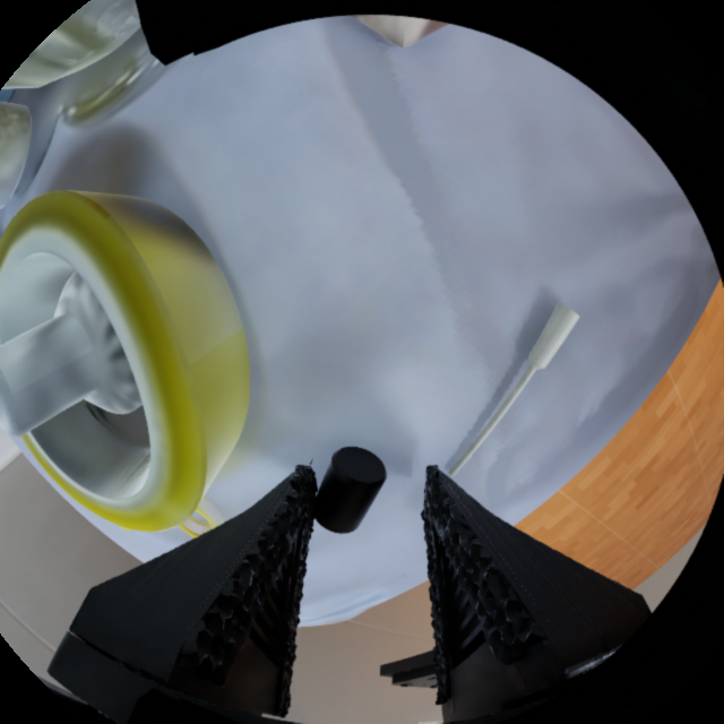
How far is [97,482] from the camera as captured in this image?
81 mm

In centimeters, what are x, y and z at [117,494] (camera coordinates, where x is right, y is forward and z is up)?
(-8.4, 7.7, -4.6)

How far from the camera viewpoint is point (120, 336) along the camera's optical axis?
0.181ft

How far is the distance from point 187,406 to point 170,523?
0.161 ft

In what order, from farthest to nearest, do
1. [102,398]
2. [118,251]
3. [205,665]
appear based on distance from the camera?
[102,398] → [118,251] → [205,665]

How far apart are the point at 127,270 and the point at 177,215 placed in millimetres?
36

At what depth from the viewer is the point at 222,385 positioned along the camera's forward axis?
2.85 inches

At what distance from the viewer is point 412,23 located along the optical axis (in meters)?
0.042

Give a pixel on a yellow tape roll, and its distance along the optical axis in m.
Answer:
(196, 422), 0.062 m

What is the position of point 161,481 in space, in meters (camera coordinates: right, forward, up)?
(-0.055, 0.069, -0.033)

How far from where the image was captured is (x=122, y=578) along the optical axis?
29 mm

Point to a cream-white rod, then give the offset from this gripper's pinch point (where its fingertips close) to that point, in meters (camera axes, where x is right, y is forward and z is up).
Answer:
(557, 326), offset (0.053, -0.022, 0.050)

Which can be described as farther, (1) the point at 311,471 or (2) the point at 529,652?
(1) the point at 311,471

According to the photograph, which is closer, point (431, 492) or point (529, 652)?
point (529, 652)

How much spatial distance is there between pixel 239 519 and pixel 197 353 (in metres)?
0.037

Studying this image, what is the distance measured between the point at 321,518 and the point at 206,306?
7.3 centimetres

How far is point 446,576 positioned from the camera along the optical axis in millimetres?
71

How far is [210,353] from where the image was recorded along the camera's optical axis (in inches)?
2.65

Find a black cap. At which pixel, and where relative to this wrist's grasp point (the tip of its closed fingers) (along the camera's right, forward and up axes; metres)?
(344,492), offset (-0.007, -0.012, 0.002)

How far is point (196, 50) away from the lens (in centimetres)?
0.8
